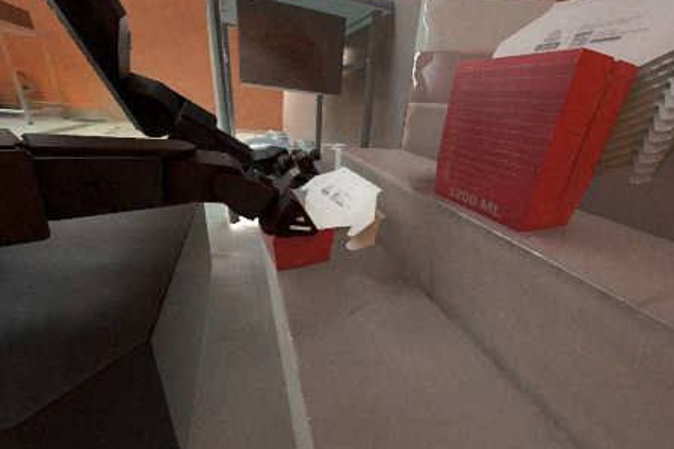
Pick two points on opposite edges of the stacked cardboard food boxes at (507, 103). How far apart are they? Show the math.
Real size ~ 18.2 cm
Edge pixels: (449, 99), (593, 111)
Size in the image = sqrt((593 - 449)**2 + (111 - 99)**2) = 144 px
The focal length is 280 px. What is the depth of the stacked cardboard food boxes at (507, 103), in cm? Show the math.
Depth = focal length * real size / size in the image = 280 * 18.2 / 144 = 35.4 cm
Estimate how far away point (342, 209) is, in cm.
58.1
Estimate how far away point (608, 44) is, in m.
0.36
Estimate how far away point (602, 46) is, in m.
0.36
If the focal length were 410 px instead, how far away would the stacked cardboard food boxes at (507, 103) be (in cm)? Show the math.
Depth = focal length * real size / size in the image = 410 * 18.2 / 144 = 51.8 cm
